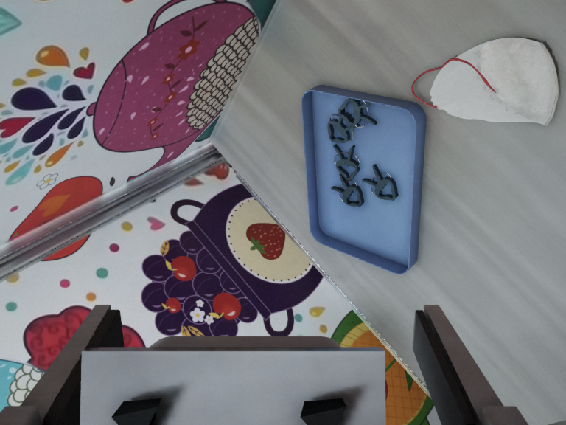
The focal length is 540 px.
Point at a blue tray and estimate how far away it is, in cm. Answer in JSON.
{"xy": [374, 224], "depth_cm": 84.0}
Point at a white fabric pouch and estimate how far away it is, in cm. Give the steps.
Pixel: (512, 92)
Edge pixels: (483, 120), (487, 42)
Apparent size = √((487 - 483)² + (120 - 42)²) = 78 px
Real size ≈ 9.0 cm
Depth = focal length × real size / apparent size = 540 × 9.0 / 78 = 62.3 cm
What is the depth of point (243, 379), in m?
0.05
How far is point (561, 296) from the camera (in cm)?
68.8
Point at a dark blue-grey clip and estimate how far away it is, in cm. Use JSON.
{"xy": [340, 153], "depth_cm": 80.8}
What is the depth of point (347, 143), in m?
0.80
